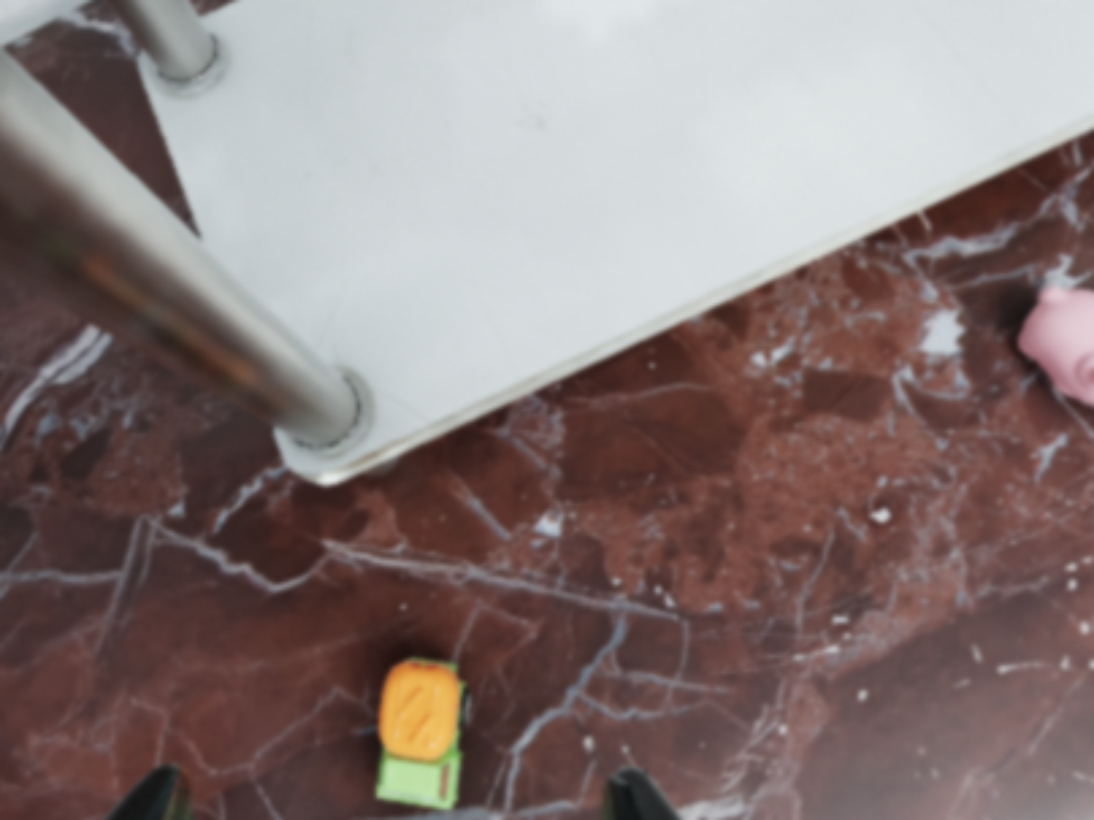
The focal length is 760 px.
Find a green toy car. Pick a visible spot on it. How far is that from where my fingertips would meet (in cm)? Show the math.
Where the fingertips would meet: at (402, 815), depth ≈ 9.3 cm
Green toy car: at (415, 713), depth ≈ 25.0 cm
Forward = object depth − fingertip depth = 25.0 − 9.3 = 15.7 cm
Right of the fingertips ≈ -0.8 cm
Down from the fingertips ≈ 5.8 cm
Straight-line distance = √(forward² + right² + down²) = √(15.7² + (-0.8)² + 5.8²) = 16.8 cm
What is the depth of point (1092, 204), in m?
0.31
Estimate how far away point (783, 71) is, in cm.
26.7
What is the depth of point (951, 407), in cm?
29.1
